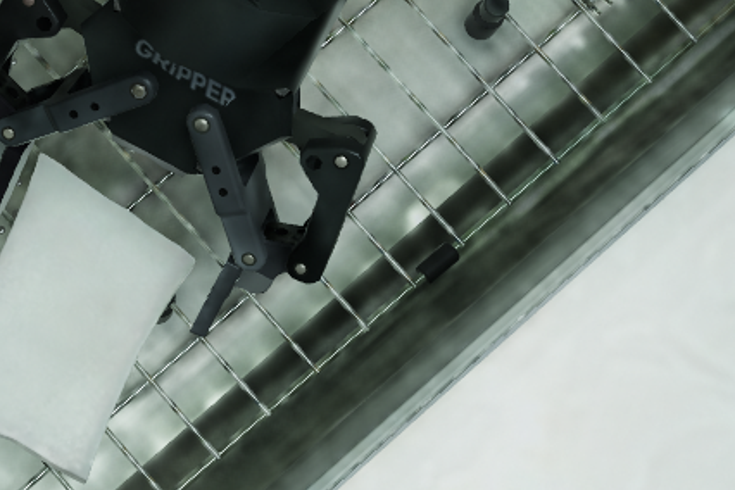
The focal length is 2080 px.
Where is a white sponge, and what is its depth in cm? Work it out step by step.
Pixel: (33, 328)
Endpoints: (0, 436), (121, 207)
Apparent size = √((121 − 0)² + (436 − 207)²) = 259 px
Real size ≈ 10.4 cm
Distance from the camera = focal length × real size / apparent size = 2080 × 10.4 / 259 = 83.5 cm
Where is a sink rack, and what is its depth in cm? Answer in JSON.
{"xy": [435, 264], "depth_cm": 85.5}
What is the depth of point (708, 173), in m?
0.641
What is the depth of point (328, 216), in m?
0.745
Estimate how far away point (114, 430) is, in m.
0.868
